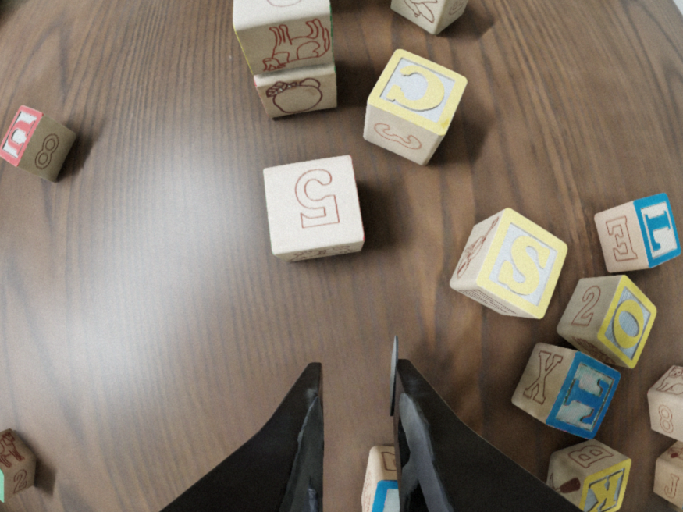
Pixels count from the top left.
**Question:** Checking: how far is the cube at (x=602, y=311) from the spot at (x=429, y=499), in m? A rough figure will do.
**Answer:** 0.11 m

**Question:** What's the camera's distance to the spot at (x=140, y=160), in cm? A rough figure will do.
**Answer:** 14 cm

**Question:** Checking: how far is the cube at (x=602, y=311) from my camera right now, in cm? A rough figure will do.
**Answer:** 11 cm

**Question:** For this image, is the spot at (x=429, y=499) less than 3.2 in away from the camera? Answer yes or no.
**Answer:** Yes

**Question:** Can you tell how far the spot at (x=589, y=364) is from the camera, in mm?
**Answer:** 101 mm

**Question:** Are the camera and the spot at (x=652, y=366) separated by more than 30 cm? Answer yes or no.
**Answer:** No

